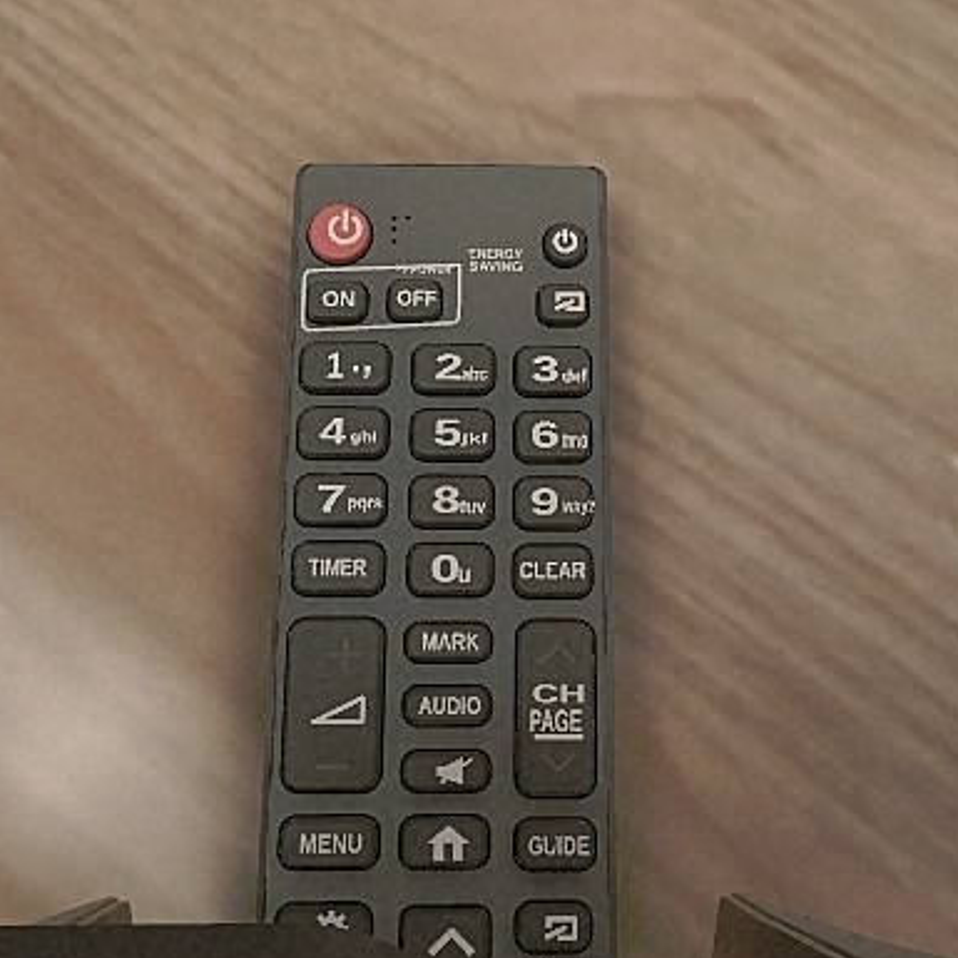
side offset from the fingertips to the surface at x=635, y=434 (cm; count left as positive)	-3
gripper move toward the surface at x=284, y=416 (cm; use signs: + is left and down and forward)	2, -4, 5
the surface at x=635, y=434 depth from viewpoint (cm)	19
